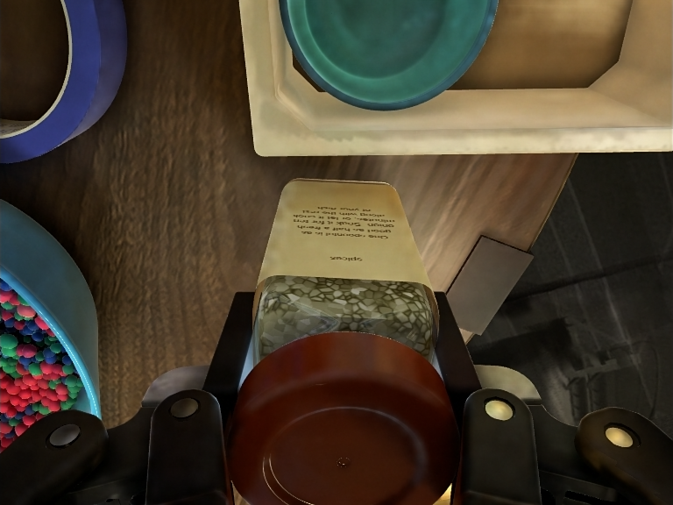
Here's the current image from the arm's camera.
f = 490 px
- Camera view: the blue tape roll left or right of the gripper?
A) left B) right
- A
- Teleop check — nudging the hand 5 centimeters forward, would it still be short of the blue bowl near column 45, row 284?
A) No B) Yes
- A
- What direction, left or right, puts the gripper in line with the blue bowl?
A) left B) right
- A
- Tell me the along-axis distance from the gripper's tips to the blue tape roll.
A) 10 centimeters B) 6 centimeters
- B
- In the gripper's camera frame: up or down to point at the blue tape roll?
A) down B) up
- B
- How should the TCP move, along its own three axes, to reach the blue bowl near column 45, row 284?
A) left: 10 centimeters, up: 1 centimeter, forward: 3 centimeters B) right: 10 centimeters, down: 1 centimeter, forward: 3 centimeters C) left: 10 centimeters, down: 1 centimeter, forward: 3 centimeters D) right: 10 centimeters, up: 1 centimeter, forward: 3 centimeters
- C
